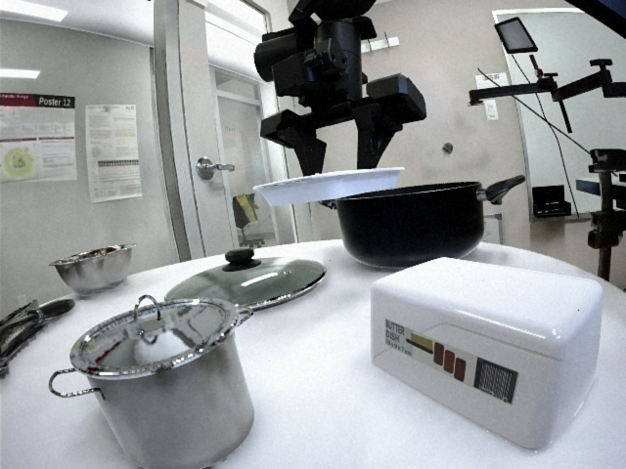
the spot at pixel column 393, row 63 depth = 64.3 in
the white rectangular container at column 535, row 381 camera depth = 4.0 in
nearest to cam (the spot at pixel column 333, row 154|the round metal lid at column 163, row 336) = The round metal lid at column 163, row 336
